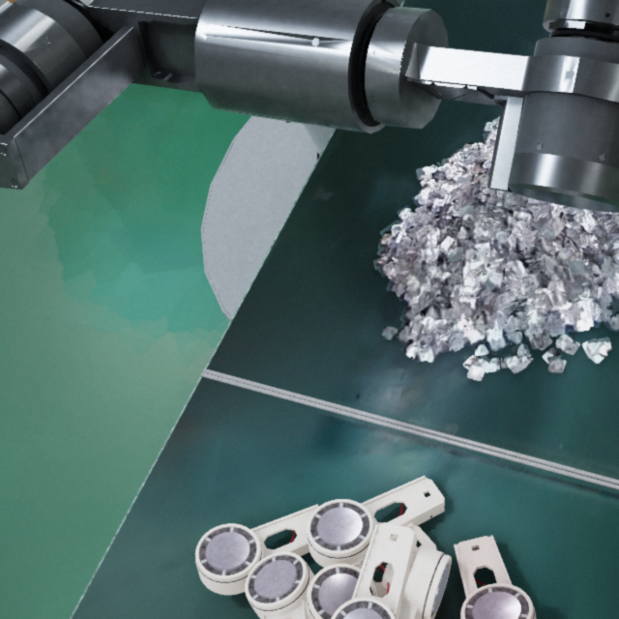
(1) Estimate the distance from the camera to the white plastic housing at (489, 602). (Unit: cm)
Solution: 90.7 cm
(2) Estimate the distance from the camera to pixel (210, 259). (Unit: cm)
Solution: 171.7 cm
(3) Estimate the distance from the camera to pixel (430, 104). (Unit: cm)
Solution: 80.3 cm
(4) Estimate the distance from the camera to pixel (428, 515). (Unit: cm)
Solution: 98.9 cm
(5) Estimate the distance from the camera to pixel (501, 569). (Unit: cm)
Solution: 94.1 cm
